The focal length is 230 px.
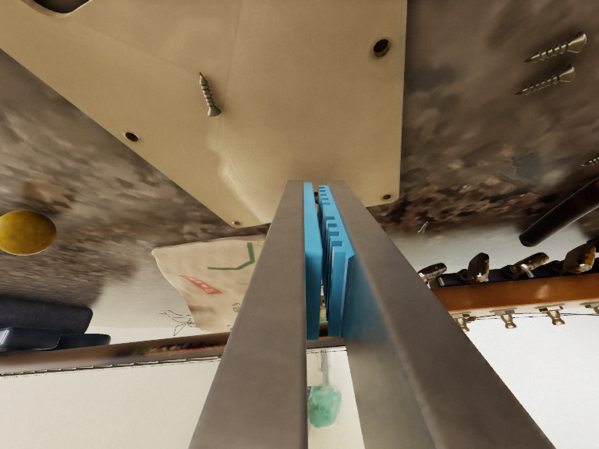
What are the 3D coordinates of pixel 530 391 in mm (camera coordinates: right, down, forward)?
(760, 550, 769)

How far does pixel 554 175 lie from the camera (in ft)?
0.32

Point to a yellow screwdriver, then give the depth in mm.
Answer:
[19, 231], 116 mm

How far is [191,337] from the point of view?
197 millimetres

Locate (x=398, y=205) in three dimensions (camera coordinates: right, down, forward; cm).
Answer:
(5.0, -1.0, 11.8)

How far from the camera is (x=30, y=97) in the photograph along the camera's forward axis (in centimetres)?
6.9

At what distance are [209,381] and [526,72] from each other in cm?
183.5

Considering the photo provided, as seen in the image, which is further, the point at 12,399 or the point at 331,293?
the point at 12,399

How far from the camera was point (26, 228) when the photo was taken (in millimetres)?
118

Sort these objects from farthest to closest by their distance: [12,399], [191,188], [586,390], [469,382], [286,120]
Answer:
[12,399], [586,390], [191,188], [286,120], [469,382]

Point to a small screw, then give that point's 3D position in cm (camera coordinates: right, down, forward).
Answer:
(572, 47), at (6.2, -4.0, 5.3)

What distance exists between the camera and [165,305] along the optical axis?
0.40 meters

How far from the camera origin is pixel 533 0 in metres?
0.05

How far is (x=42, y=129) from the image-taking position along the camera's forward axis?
0.258 feet

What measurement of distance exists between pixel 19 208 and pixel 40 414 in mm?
1670

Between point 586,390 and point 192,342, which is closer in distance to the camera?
point 192,342

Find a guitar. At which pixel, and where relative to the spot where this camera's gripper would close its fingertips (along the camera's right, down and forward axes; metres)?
[546, 291], offset (0.134, 0.043, 0.047)

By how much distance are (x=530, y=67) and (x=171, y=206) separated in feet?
0.47

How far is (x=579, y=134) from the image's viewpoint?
79 mm

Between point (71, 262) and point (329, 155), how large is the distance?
24.6cm
